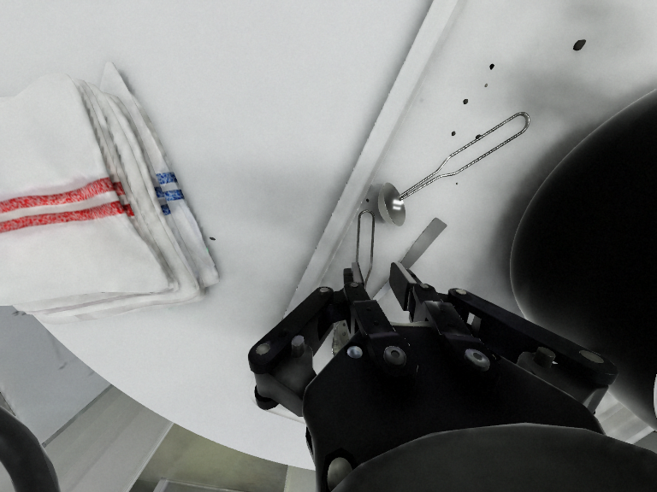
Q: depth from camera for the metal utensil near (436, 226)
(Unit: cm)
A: Approximately 17.4 cm
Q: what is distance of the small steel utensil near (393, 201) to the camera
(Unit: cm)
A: Approximately 16.9 cm
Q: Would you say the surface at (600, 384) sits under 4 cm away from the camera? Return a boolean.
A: False
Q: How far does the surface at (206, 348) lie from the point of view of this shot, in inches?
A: Approximately 9.5 in
